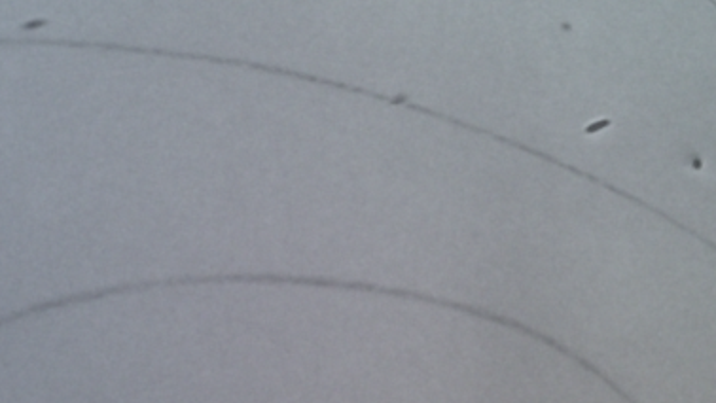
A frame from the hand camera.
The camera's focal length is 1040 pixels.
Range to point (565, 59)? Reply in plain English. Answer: The distance from the camera to point (565, 59) is 24.0 cm.
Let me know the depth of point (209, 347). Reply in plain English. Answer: Point (209, 347) is at a depth of 19.9 cm.
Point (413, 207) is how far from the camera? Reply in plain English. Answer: From where the picture was taken, point (413, 207) is about 21.7 cm away.
